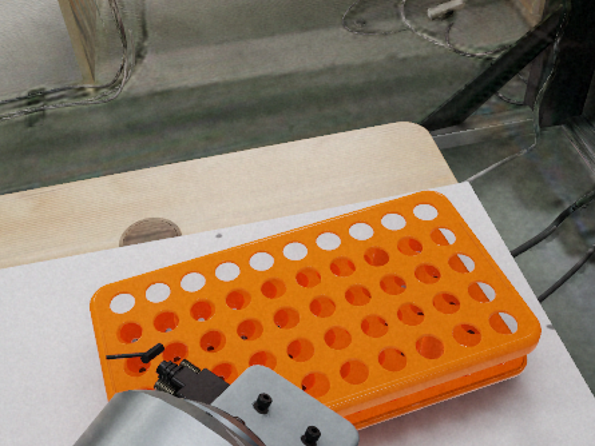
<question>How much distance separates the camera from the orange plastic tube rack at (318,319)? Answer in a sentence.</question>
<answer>Looking through the camera, the orange plastic tube rack at (318,319) is about 0.41 meters away.</answer>
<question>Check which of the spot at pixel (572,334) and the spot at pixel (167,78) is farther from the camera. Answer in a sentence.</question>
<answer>Between the spot at pixel (572,334) and the spot at pixel (167,78), the one lying at greater depth is the spot at pixel (167,78).</answer>
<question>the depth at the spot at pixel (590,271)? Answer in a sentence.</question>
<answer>Looking through the camera, the spot at pixel (590,271) is about 1.35 meters away.</answer>
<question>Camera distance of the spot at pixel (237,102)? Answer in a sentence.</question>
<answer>The depth of the spot at pixel (237,102) is 1.73 meters.</answer>
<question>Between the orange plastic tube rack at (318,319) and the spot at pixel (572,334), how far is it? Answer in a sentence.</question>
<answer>The distance from the spot at pixel (572,334) to the orange plastic tube rack at (318,319) is 0.96 meters.</answer>
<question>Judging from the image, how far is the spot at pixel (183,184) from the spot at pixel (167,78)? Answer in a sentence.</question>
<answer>The estimated distance from the spot at pixel (167,78) to the spot at pixel (183,184) is 1.30 meters.</answer>
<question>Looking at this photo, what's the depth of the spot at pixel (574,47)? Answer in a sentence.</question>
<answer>Seen from the camera, the spot at pixel (574,47) lies at a depth of 1.43 meters.</answer>
